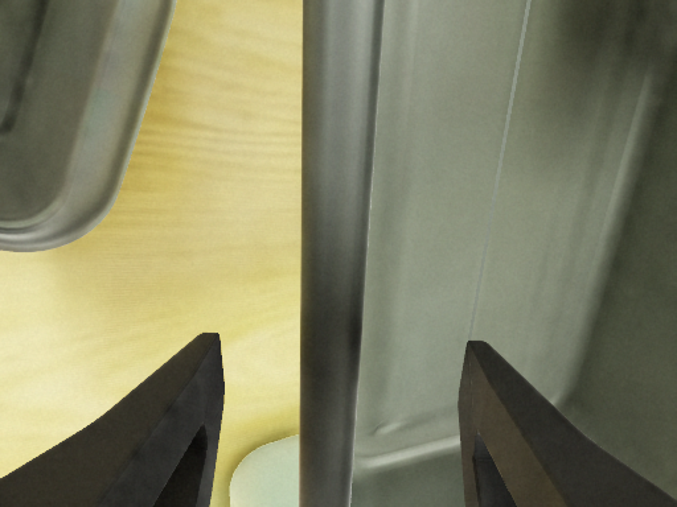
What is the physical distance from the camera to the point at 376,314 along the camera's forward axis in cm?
17.6

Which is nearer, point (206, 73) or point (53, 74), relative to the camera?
point (53, 74)

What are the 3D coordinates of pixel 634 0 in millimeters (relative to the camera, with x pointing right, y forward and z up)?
(66, 153, 56)

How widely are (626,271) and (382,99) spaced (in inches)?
3.61

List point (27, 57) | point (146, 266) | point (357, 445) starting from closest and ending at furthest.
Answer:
1. point (357, 445)
2. point (27, 57)
3. point (146, 266)

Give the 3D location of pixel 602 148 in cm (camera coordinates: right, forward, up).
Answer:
(6.7, 17.3, 2.7)

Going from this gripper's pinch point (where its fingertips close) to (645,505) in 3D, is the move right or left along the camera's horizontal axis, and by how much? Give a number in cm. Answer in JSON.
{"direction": "right", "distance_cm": 2.8}

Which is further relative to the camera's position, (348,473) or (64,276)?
(64,276)

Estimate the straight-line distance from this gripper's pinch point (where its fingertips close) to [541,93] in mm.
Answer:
84

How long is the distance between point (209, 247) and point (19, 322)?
0.307 ft

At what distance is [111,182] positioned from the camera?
25.5cm

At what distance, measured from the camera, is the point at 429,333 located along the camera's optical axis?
0.186 meters

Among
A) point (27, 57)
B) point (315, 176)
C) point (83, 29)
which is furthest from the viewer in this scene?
point (27, 57)

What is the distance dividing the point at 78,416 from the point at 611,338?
25.6 centimetres

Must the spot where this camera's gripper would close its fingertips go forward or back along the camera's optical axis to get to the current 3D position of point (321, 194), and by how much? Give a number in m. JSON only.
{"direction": "back", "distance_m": 0.028}

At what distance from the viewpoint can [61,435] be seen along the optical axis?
338 mm

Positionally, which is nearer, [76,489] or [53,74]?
[76,489]

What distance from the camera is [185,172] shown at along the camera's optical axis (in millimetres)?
327

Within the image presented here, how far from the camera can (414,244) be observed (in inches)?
6.60

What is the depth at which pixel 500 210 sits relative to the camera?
6.75 inches

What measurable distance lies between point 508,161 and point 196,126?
0.195 meters

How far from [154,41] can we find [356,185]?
7.36 inches

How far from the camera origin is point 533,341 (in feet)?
0.664

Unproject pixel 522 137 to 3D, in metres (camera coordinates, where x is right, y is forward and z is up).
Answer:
(0.044, 0.162, 0.027)

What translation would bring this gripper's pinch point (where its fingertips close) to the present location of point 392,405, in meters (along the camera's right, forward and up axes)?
(0.015, 0.082, -0.025)

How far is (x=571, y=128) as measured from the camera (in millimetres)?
166

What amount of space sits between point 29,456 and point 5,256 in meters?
0.103
